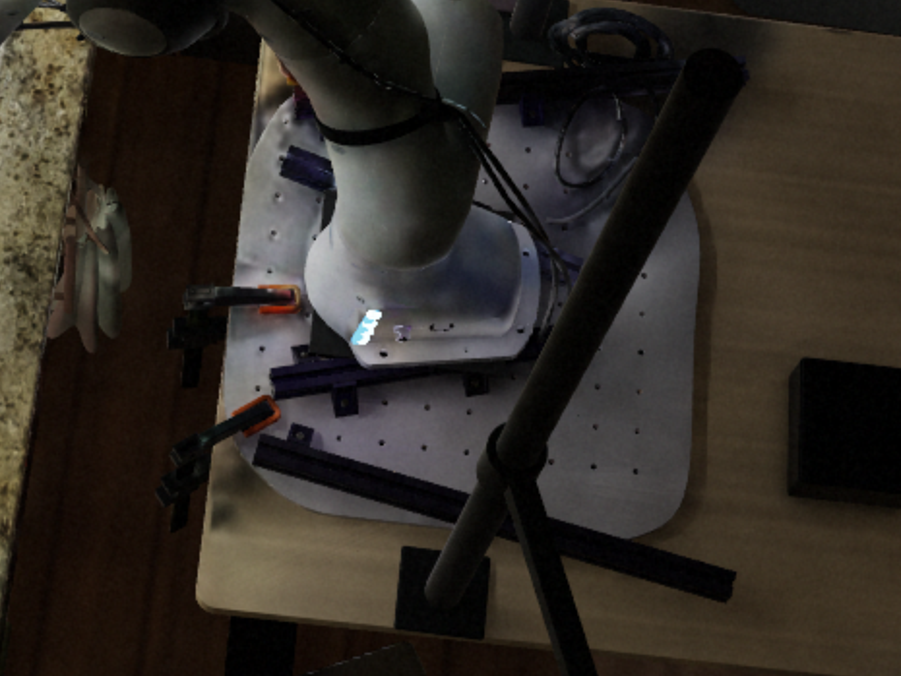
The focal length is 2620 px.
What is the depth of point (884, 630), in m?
2.444
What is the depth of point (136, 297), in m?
3.413
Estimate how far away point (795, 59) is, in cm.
267.4
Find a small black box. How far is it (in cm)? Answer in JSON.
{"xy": [832, 452], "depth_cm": 245.2}
